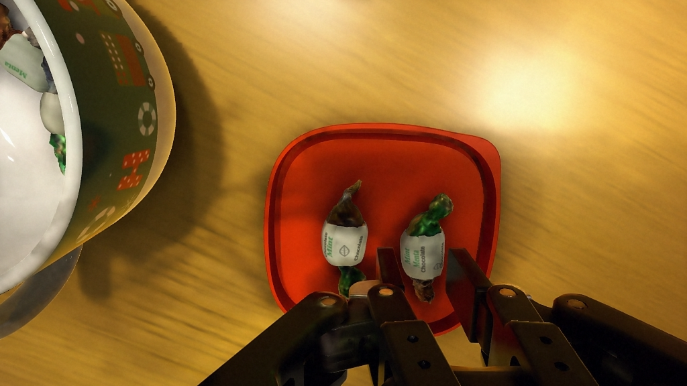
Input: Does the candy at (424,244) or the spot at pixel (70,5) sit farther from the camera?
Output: the candy at (424,244)
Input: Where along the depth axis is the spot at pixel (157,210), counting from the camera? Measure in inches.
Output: approximately 8.0 in
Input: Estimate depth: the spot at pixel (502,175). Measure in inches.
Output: approximately 7.6 in
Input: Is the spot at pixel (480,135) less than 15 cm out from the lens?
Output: no
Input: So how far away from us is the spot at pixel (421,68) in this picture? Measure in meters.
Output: approximately 0.180 m
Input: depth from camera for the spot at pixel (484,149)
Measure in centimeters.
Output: approximately 17.6 cm
